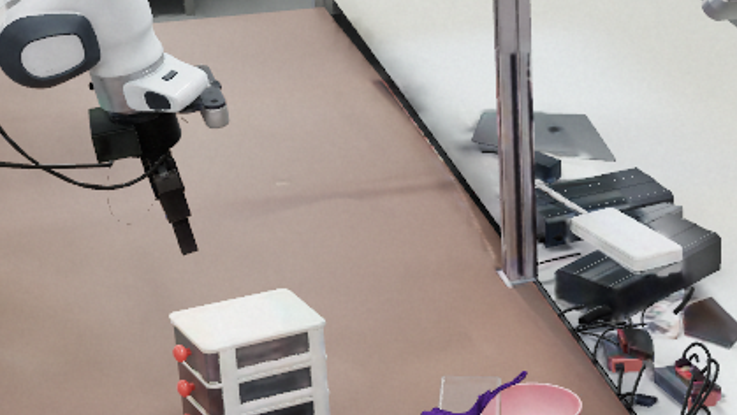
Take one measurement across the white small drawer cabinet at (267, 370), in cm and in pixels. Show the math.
Physical size ≈ 18.8 cm
Opposite edges: (177, 383), (325, 363)
Size in the image = √((325 - 177)² + (383 - 363)²) = 149 px
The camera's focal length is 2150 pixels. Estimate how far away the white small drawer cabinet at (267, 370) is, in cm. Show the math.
Depth = focal length × physical size / size in the image = 2150 × 18.8 / 149 = 271.3 cm
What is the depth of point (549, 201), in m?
3.46
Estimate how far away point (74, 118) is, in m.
3.93
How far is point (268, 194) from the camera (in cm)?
358.4
